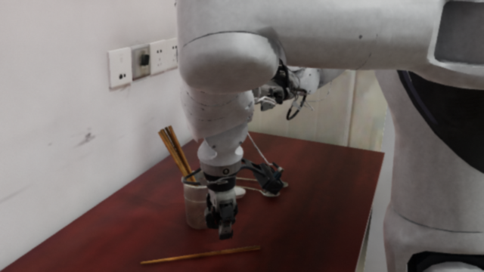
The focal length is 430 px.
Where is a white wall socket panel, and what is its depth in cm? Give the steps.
Location: (153, 57)
Endpoints: (157, 40), (159, 72)
Size in pixels = sqrt((159 - 157)^2 + (72 - 40)^2) = 32 px
Actual size: about 8.8 cm
Depth = focal length * actual size / size in pixels = 430 * 8.8 / 32 = 118.3 cm
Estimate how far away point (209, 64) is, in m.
0.391
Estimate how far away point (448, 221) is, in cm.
69.7
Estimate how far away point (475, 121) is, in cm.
62.5
